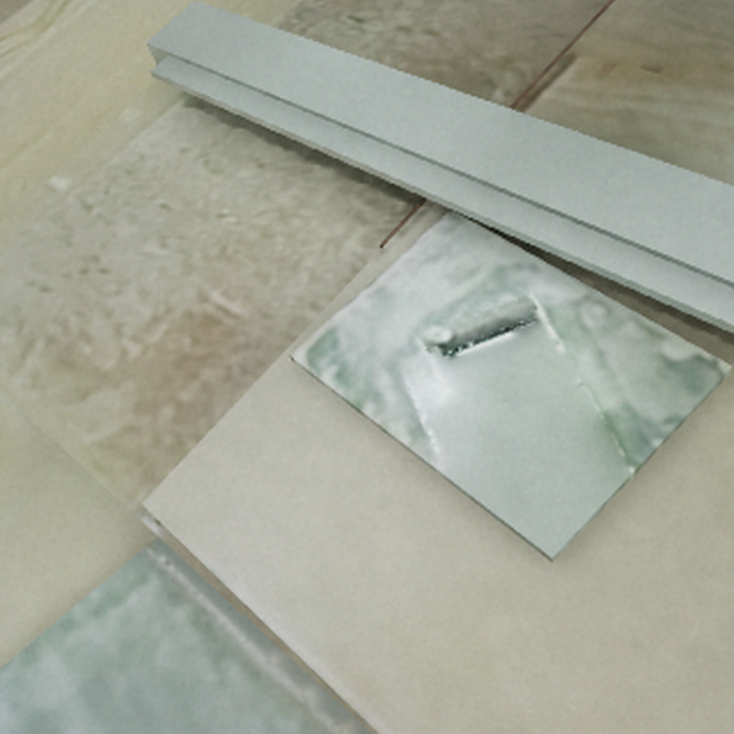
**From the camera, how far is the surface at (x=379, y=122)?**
28.6 centimeters

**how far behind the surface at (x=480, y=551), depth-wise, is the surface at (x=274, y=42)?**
11.0 centimeters

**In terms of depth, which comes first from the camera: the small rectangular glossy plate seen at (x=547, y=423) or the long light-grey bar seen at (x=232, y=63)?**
the small rectangular glossy plate

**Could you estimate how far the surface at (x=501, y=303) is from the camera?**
25.2 centimeters

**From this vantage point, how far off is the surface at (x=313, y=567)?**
22.2 centimeters

